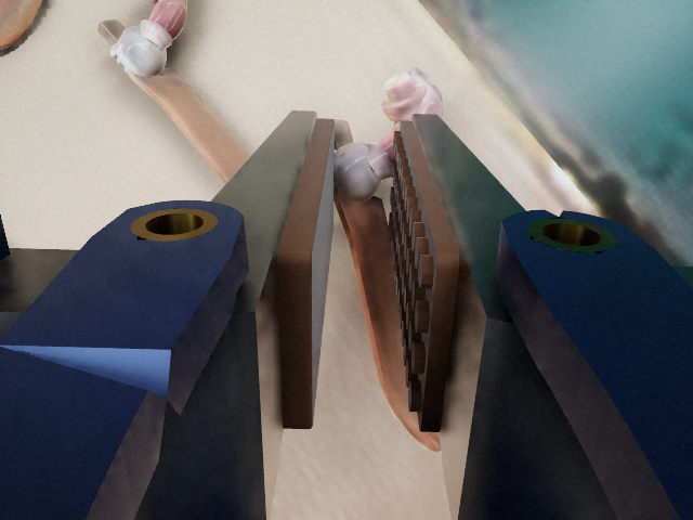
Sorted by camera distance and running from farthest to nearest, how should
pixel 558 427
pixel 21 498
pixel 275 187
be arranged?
pixel 275 187, pixel 558 427, pixel 21 498

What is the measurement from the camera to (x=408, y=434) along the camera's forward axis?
119mm

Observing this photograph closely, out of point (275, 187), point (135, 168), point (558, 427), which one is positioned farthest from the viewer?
point (135, 168)

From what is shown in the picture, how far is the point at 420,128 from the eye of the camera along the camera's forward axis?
90 mm

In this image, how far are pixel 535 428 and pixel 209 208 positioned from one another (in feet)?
0.10

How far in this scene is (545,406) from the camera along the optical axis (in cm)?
4.3

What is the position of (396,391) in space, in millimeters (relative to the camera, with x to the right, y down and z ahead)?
(8, 22, 99)

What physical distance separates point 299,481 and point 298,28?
95 mm

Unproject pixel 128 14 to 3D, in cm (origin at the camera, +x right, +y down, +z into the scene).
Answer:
(-4.8, -5.4, 13.1)

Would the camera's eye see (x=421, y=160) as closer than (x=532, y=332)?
No

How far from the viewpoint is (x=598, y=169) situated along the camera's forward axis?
12.7 centimetres

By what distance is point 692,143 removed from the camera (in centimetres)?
12.8

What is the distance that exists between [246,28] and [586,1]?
7.5cm

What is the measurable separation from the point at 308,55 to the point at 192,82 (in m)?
0.03

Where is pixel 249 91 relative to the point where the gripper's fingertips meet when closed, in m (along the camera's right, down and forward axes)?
(-0.024, -0.023, 0.027)

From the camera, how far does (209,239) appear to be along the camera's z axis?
0.04 m

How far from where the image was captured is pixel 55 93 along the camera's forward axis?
0.424 feet

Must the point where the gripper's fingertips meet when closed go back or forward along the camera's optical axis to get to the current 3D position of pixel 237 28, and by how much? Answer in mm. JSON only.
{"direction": "forward", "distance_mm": 29}

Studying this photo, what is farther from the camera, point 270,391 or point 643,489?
point 270,391

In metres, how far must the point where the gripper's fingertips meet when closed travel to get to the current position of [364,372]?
0.04

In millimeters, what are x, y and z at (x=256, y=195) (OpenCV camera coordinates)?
(-9, -7, 62)

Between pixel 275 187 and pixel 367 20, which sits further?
pixel 367 20

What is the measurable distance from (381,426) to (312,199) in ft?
0.23

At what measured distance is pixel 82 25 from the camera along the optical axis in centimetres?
13.1

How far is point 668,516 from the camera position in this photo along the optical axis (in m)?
0.02

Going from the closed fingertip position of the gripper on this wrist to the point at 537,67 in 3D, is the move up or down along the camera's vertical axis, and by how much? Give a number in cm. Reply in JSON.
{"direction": "up", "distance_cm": 2.8}

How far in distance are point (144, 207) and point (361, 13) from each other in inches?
3.97
